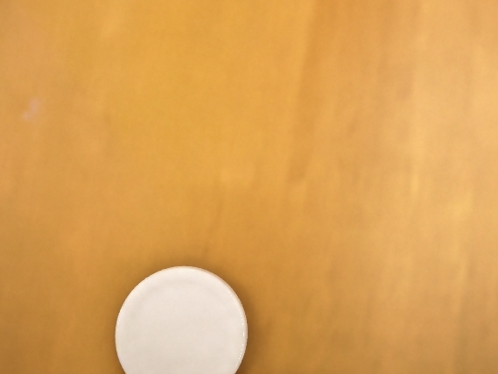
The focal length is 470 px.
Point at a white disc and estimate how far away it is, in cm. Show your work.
Position in the image: (196, 335)
Edge pixels: (116, 322), (246, 322)
Apparent size = 246 - 116 = 130 px
True size: about 2.9 cm
Distance = focal length * true size / apparent size = 470 * 2.9 / 130 = 10.5 cm
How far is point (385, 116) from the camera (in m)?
0.114
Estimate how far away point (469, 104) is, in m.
0.114
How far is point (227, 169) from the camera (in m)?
0.113
